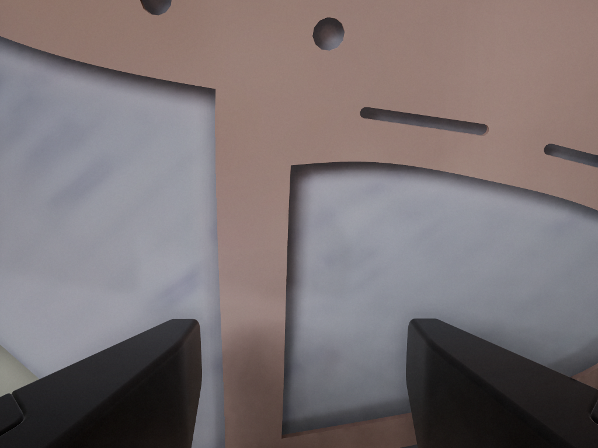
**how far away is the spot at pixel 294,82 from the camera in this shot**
About 9.4 cm

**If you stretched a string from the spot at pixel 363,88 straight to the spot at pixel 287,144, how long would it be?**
About 1.4 cm

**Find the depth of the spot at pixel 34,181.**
About 10.4 cm

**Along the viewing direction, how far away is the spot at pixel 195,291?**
About 10.9 cm

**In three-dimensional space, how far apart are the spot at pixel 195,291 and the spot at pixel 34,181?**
About 3.2 cm

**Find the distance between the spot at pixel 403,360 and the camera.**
About 11.2 cm

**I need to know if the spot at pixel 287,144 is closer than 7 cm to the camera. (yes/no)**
No

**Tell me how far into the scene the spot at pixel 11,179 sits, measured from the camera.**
About 10.4 cm

